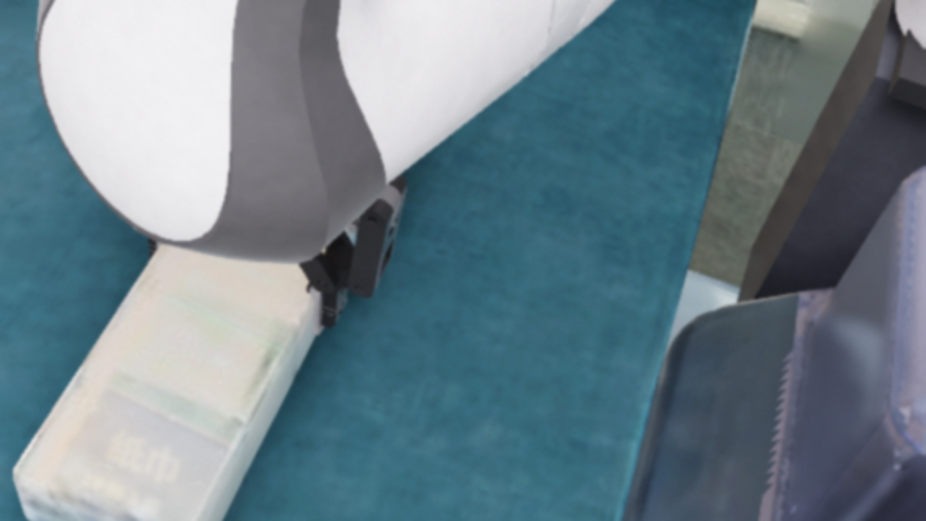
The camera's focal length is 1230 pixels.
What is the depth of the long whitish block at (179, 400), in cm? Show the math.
True size ≈ 8.3 cm
Edge pixels: (89, 355), (261, 442)
Size in pixels = √((261 - 89)² + (442 - 355)²) = 193 px
Depth = focal length · true size / size in pixels = 1230 · 8.3 / 193 = 52.9 cm
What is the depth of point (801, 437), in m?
0.740
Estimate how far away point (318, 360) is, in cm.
59.1
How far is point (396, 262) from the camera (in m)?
0.635
